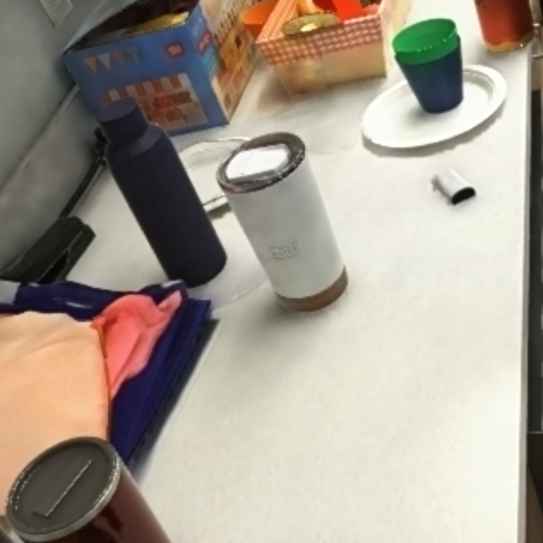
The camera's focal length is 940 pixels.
### Judging from the image, how far is the dark blue water bottle at (161, 218) from the orange checkered basket at (329, 45)? Tell me briefly.
Approximately 40.7 centimetres.

### Judging from the image, how far is the blue cup at (432, 96) from the white tumbler at (292, 244)? Tell me briefly.
Approximately 35.4 centimetres.

### Judging from the image, how far is point (399, 319) from point (168, 247)? Tell me briefly.
Approximately 27.2 centimetres.

